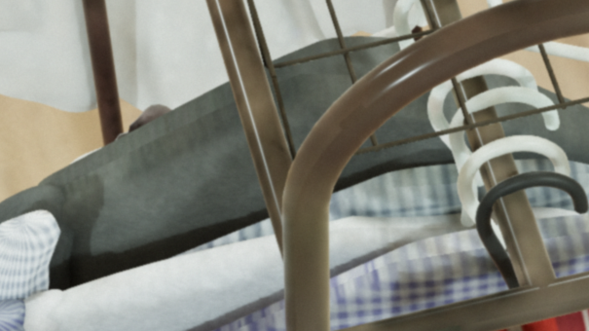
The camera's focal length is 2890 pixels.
The camera sees the spot at <10, 212> at a depth of 1.5 m.
Straight-line distance, the checkered shirt at pixel <0, 257> to the spot at <331, 296>: 0.2 m.
Seen from the camera, the checkered shirt at pixel <0, 257> lies at a depth of 1.4 m.
The z-distance from the camera to the spot at <17, 76> is 2.4 m.
